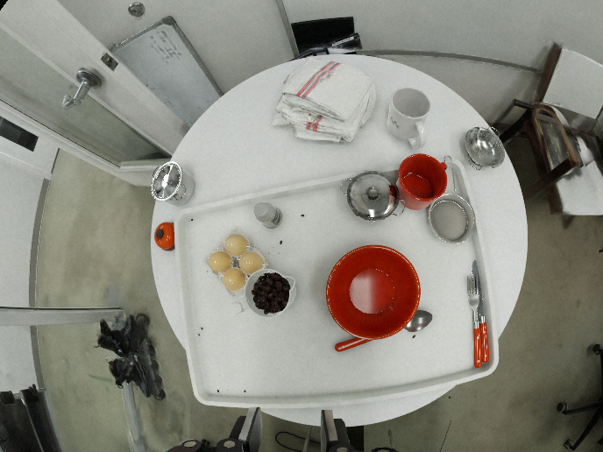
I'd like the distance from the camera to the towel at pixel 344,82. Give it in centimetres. 50.2 cm, roughly.
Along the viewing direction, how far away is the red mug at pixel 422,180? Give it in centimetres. About 49.4 cm.
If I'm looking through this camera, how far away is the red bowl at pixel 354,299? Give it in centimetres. Somewhere near 47.3 cm.
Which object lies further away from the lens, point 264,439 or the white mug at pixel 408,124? My answer is point 264,439.
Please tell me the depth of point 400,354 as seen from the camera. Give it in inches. Around 17.2 in.
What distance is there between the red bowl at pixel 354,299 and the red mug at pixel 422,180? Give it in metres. They're about 0.274 m apart.
